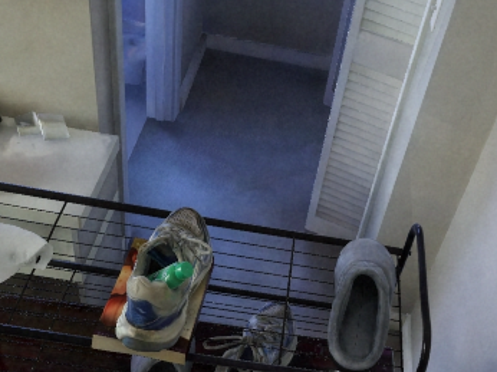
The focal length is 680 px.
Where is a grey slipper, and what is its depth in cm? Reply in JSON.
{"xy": [362, 272], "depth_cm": 103.6}
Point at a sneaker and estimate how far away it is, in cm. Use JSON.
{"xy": [155, 318], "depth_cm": 89.8}
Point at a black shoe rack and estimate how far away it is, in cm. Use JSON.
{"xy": [244, 365], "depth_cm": 98.3}
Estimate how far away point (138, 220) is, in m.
2.670
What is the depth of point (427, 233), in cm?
217.6
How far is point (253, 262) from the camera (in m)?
2.624
